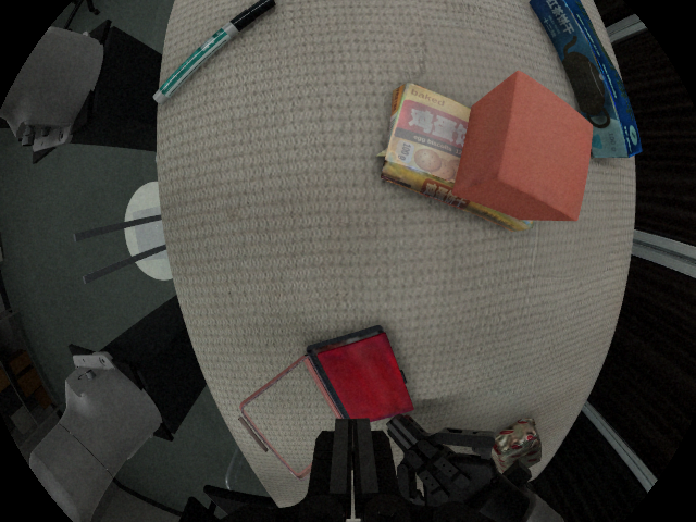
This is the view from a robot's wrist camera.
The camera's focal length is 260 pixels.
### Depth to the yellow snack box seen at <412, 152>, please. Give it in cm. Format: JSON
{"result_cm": 18.6}

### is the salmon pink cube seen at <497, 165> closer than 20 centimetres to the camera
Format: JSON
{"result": true}

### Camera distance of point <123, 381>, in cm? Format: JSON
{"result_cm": 25.6}

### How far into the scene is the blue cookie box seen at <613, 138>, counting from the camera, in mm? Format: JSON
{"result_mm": 149}

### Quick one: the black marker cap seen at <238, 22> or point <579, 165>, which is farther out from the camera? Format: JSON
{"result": "black marker cap seen at <238, 22>"}

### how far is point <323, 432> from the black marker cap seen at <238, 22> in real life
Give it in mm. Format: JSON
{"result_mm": 305}

